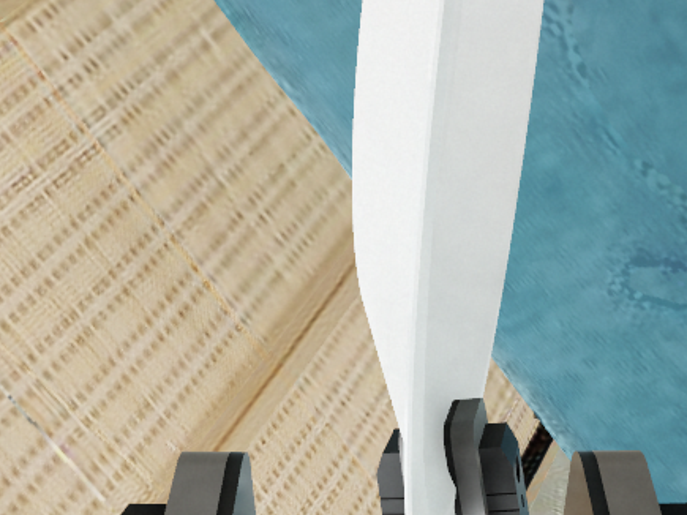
Compute the depth of the white round plate at 430,157 in camera coordinates. Use inches. Format: JSON
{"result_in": 4.9}
Checking: how far is the point at 473,316 from my camera right now? Use inches. Format: JSON
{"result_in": 11.2}
Compared to the point at 435,19, how much farther from the lens is the point at 419,492? Use inches. Format: JSON
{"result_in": 1.7}
What depth would a depth sensor at the camera report for the point at 498,105? Use inches. Format: JSON
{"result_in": 11.8}
In three-dimensional space, how far apart are the point at 466,217 and the white round plate at 430,157? Use inches. Format: JSON
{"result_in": 6.5}
How far off is the point at 477,289 from the point at 477,381? Use inches. Format: JSON
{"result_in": 1.0}
Can you tell how far the point at 466,217 is from the camera? Use inches. Format: JSON
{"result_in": 11.4}
How far does the camera sit from the point at 477,381? Use inches. Format: JSON
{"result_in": 10.9}
